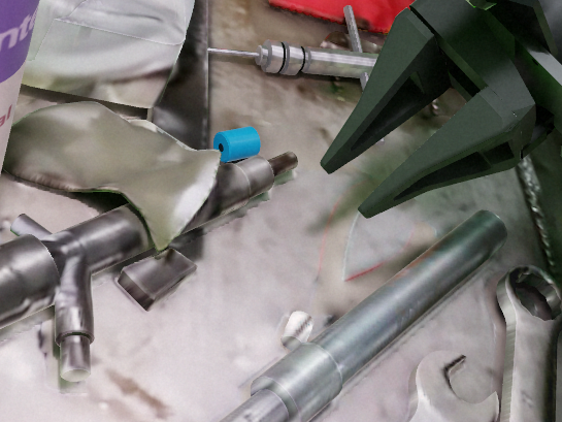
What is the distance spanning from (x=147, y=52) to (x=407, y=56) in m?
0.136

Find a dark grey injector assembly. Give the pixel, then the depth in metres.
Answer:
(38, 272), 0.369 metres

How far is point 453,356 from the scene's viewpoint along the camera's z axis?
456mm

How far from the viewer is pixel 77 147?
1.421 ft

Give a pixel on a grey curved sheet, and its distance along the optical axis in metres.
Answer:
(125, 158), 0.439 metres

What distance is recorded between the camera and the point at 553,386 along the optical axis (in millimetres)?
460

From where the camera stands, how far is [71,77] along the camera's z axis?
1.487 ft

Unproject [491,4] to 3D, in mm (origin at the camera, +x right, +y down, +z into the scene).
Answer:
(76, -74, 321)

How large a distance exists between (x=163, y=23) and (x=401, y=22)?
124 millimetres

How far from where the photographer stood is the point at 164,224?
0.410m

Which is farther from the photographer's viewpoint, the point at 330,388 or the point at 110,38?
the point at 110,38

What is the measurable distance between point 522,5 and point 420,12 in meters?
0.048

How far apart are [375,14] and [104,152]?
0.831 ft

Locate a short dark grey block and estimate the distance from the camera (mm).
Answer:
[162,267], 417 mm

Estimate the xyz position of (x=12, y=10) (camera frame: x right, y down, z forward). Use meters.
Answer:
(-0.086, -0.064, 0.288)

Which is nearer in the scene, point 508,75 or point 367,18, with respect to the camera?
point 508,75

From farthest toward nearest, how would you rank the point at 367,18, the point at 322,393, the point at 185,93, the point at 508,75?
the point at 367,18, the point at 185,93, the point at 322,393, the point at 508,75

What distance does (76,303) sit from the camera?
37.4 cm

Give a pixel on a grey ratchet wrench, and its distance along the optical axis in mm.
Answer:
(349, 349), 410 mm

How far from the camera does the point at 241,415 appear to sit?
14.71 inches

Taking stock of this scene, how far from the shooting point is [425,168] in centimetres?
38.1
